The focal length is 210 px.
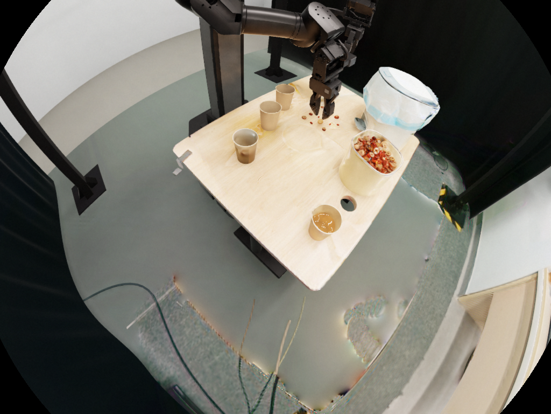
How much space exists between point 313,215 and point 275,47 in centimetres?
188.9

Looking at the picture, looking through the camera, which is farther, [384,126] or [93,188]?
[93,188]

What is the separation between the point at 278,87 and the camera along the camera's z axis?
67.5 cm

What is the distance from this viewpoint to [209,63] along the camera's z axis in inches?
26.41

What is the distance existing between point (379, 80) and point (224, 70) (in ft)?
1.923

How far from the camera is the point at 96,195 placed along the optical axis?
3.646 feet

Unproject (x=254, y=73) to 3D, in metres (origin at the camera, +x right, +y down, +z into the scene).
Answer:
(-0.222, -1.396, 1.883)

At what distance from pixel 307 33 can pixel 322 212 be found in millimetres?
443

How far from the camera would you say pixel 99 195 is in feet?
3.676

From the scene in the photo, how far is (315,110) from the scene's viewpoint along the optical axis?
0.647 metres

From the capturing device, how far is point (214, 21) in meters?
0.282

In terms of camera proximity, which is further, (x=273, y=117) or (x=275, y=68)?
(x=275, y=68)

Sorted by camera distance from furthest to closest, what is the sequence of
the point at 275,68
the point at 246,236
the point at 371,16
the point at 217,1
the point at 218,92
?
the point at 275,68
the point at 246,236
the point at 218,92
the point at 371,16
the point at 217,1

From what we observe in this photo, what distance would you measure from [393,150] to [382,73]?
0.256 m

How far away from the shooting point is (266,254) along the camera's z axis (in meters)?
1.041

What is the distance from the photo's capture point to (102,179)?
46.34 inches

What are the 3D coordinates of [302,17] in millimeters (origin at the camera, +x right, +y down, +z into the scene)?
(62, -442, 348)
